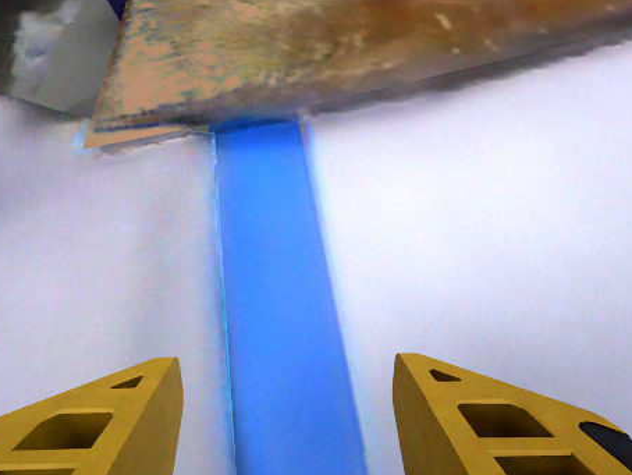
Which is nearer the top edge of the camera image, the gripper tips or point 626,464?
the gripper tips
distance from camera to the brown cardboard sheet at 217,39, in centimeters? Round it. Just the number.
30
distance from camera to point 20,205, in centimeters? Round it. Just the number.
29
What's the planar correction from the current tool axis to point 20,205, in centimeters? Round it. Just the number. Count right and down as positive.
(-19, 5)
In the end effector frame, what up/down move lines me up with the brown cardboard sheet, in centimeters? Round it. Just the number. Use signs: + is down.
-5
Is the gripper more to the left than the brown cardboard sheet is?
no
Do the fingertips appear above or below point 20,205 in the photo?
below
